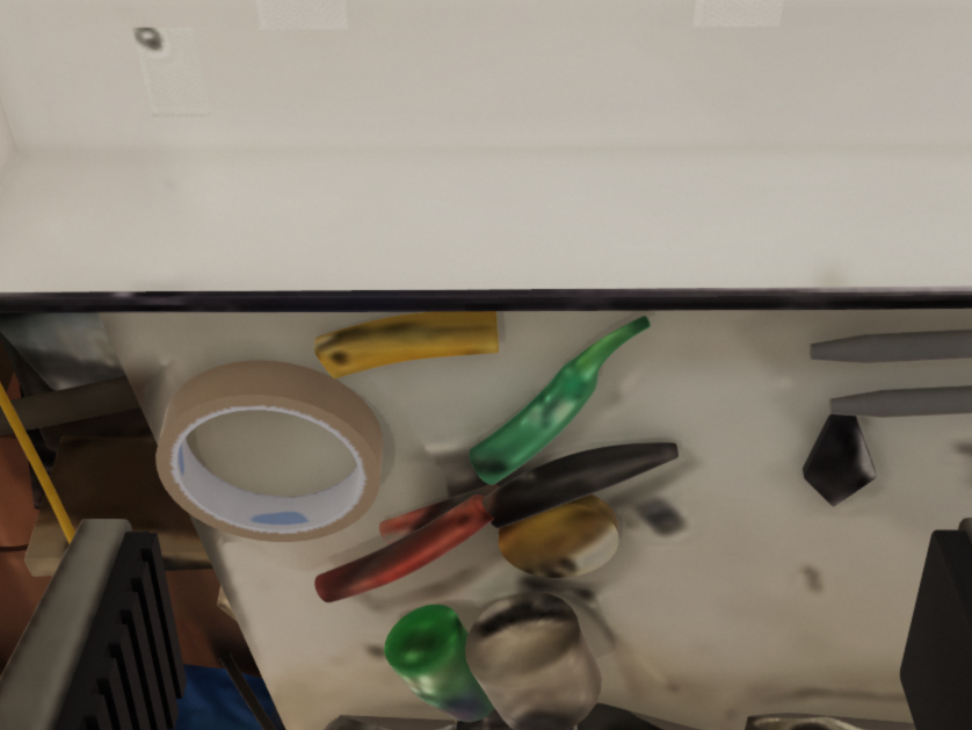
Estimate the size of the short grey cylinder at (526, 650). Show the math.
True span ≈ 6.6 cm
Edge pixels: (502, 600), (566, 729)
Span in the image = sqrt((566 - 502)^2 + (729 - 600)^2) = 144 px
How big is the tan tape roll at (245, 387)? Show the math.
True span ≈ 8.6 cm
Edge pixels: (161, 429), (381, 473)
Span in the image = sqrt((381 - 161)^2 + (473 - 429)^2) = 224 px
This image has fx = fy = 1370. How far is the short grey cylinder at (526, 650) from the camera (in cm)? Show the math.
Distance = focal length * true span / span in the image = 1370 * 6.6 / 144 = 62.8 cm
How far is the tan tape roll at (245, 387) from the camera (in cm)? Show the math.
Distance = focal length * true span / span in the image = 1370 * 8.6 / 224 = 52.6 cm
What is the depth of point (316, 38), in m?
0.409
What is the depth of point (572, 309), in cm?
46.0
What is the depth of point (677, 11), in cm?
40.5
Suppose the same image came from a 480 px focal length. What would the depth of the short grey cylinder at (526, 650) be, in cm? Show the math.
Distance = focal length * true span / span in the image = 480 * 6.6 / 144 = 22.0 cm
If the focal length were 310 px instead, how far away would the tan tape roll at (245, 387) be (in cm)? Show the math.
Distance = focal length * true span / span in the image = 310 * 8.6 / 224 = 11.9 cm
